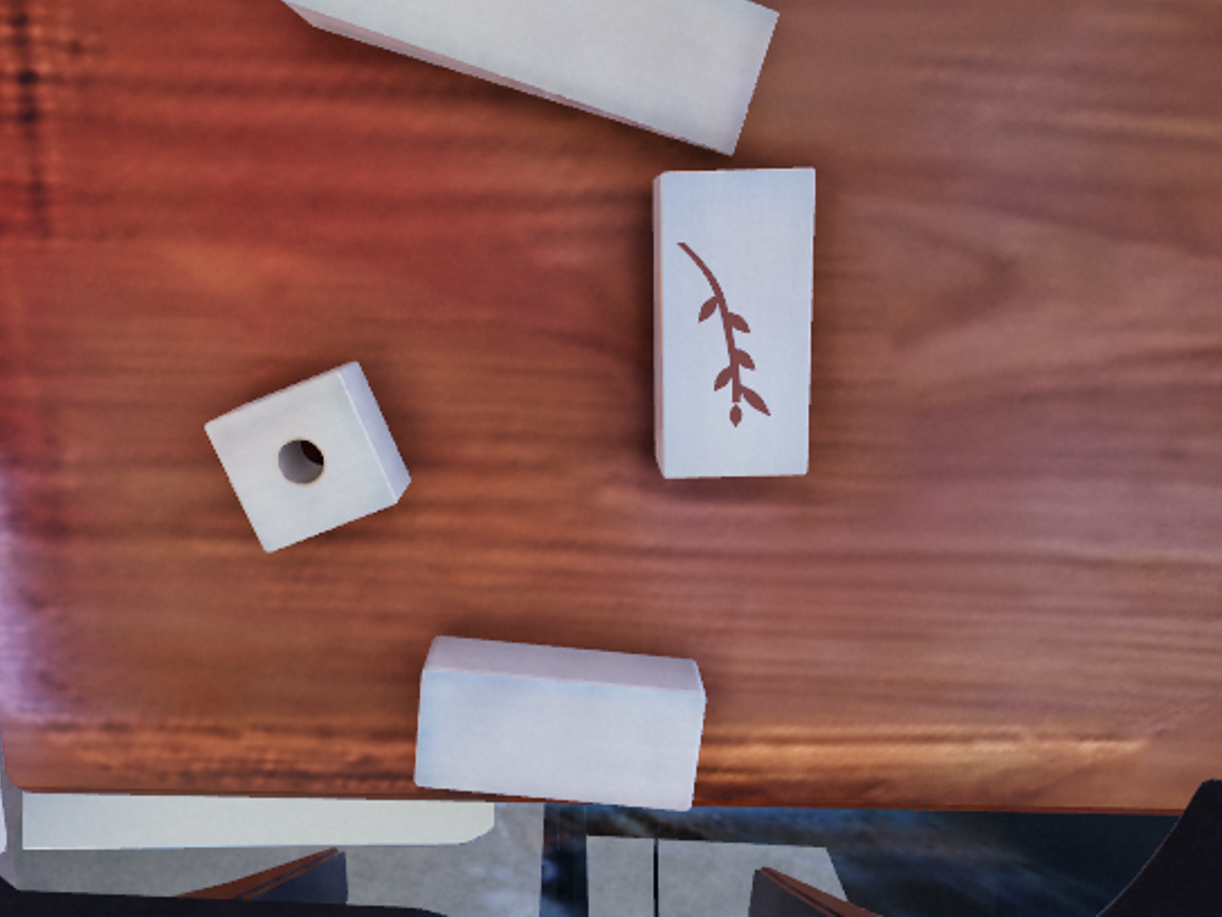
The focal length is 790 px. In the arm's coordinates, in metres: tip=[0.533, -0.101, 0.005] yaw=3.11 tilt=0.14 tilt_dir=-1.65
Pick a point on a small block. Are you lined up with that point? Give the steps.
Small block: pixel (302, 509)
Going straight down, the gripper lands at: (552, 769)
Gap right in the image ≈ -0.053 m
Gap up in the image ≈ 0.057 m
Image right, in the arm's axes = (cos(yaw), sin(yaw)) = (cos(3.11), sin(3.11)) = (-1.000, 0.032)
Image up, in the arm's axes = (-sin(yaw), cos(yaw)) = (-0.032, -1.000)
Move = gap right × image right + gap up × image up = -0.053 × (-1.000, 0.032) + 0.057 × (-0.032, -1.000) = (0.051, -0.059) m
New position = tip + move = (0.533, -0.101) + (0.051, -0.059) = (0.584, -0.160) m
Length of the move = √(0.051² + (-0.059)²) = 0.078 m
Lined up (within 0.02 m)? 0.078 ≥ 0.02, so no
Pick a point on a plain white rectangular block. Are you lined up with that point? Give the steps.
Plain white rectangular block: pixel (526, 691)
Going straight down, the gripper lands at: (552, 769)
Gap right in the image ≈ -0.006 m
Gap up in the image ≈ 0.018 m
Image right, in the arm's axes = (cos(yaw), sin(yaw)) = (cos(3.11), sin(3.11)) = (-1.000, 0.032)
Image up, in the arm's axes = (-sin(yaw), cos(yaw)) = (-0.032, -1.000)
Move = gap right × image right + gap up × image up = -0.006 × (-1.000, 0.032) + 0.018 × (-0.032, -1.000) = (0.005, -0.018) m
New position = tip + move = (0.533, -0.101) + (0.005, -0.018) = (0.538, -0.119) m
Length of the move = √(0.005² + (-0.018)²) = 0.019 m
Lined up (within 0.02 m)? 0.019 < 0.02, so yes
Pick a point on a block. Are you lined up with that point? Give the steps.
Block: pixel (753, 252)
Going straight down, the gripper lands at: (552, 769)
Gap right in the image ≈ 0.035 m
Gap up in the image ≈ 0.113 m
Image right, in the arm's axes = (cos(yaw), sin(yaw)) = (cos(3.11), sin(3.11)) = (-1.000, 0.032)
Image up, in the arm's axes = (-sin(yaw), cos(yaw)) = (-0.032, -1.000)
Move = gap right × image right + gap up × image up = 0.035 × (-1.000, 0.032) + 0.113 × (-0.032, -1.000) = (-0.039, -0.112) m
New position = tip + move = (0.533, -0.101) + (-0.039, -0.112) = (0.494, -0.213) m
Length of the move = √((-0.039)² + (-0.112)²) = 0.119 m
Lined up (within 0.02 m)? 0.119 ≥ 0.02, so no
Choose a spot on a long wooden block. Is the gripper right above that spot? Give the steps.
Long wooden block: pixel (605, 19)
Going straight down, the gripper lands at: (552, 769)
Gap right in the image ≈ 0.005 m
Gap up in the image ≈ 0.156 m
Image right, in the arm's axes = (cos(yaw), sin(yaw)) = (cos(3.11), sin(3.11)) = (-1.000, 0.032)
Image up, in the arm's axes = (-sin(yaw), cos(yaw)) = (-0.032, -1.000)
Move = gap right × image right + gap up × image up = 0.005 × (-1.000, 0.032) + 0.156 × (-0.032, -1.000) = (-0.010, -0.156) m
New position = tip + move = (0.533, -0.101) + (-0.010, -0.156) = (0.523, -0.257) m
Length of the move = √((-0.010)² + (-0.156)²) = 0.156 m
Lined up (within 0.02 m)? 0.156 ≥ 0.02, so no
